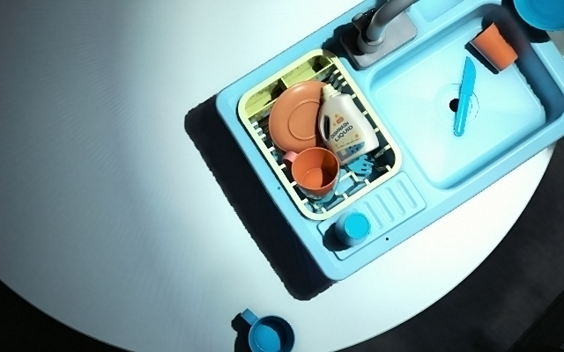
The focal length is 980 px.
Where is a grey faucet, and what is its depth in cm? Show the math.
Pixel: (376, 35)
Edges: (346, 51), (406, 13)
Span in pixels = sqrt((406 - 346)^2 + (51 - 13)^2) = 71 px
Physical span: about 8.6 cm
Depth = focal length * physical span / span in pixels = 980 * 8.6 / 71 = 118.7 cm
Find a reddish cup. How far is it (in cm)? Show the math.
Pixel: (489, 44)
Edges: (484, 57), (506, 38)
Span in pixels = sqrt((506 - 484)^2 + (57 - 38)^2) = 29 px
Physical span: about 3.5 cm
Depth = focal length * physical span / span in pixels = 980 * 3.5 / 29 = 118.3 cm
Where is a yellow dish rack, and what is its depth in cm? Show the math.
Pixel: (313, 62)
Edges: (278, 71), (360, 197)
Span in pixels = sqrt((360 - 278)^2 + (197 - 71)^2) = 150 px
Physical span: about 18.0 cm
Depth = focal length * physical span / span in pixels = 980 * 18.0 / 150 = 117.6 cm
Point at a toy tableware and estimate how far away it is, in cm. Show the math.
Pixel: (311, 170)
Edges: (303, 150), (330, 193)
Span in pixels = sqrt((330 - 303)^2 + (193 - 150)^2) = 51 px
Physical span: about 6.2 cm
Depth = focal length * physical span / span in pixels = 980 * 6.2 / 51 = 119.1 cm
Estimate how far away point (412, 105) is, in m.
1.243
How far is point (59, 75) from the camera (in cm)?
126.5
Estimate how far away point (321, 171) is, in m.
1.217
